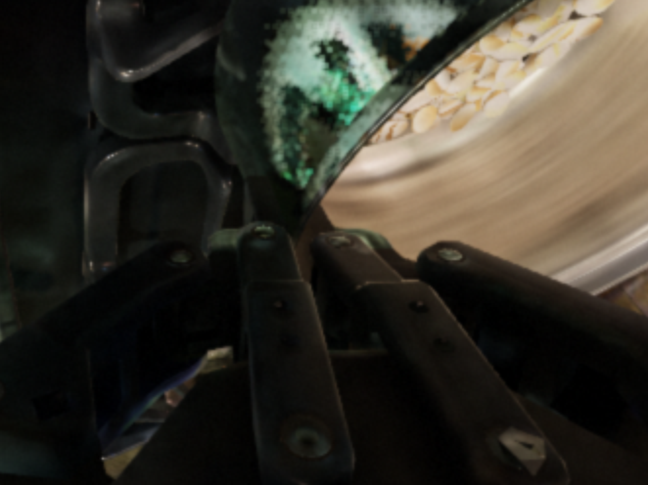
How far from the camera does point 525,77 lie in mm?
273

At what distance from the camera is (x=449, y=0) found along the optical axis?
123mm

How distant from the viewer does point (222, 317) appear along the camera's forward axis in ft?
0.397

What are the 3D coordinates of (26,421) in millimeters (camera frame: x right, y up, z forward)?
(-40, -24, 74)

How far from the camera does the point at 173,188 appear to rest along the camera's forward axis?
34.4cm

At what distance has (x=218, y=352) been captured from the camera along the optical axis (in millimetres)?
530

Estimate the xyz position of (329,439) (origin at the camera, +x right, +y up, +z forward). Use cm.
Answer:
(-0.1, -2.3, 7.6)

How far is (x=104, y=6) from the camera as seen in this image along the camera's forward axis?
19.9 cm

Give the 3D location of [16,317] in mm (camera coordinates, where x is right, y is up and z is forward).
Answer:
(-220, -55, 382)

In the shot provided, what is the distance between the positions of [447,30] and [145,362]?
0.292 feet

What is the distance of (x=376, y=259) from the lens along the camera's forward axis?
0.125 m

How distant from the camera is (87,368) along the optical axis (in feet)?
0.280

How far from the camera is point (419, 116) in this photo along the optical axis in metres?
0.268
